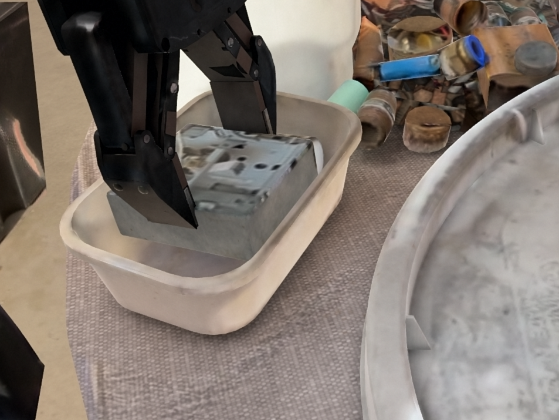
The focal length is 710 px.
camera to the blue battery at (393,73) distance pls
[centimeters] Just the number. 42.7
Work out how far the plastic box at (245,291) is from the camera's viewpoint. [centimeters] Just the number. 30.1
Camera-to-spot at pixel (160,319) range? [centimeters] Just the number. 32.7
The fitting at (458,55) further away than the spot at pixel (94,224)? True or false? True
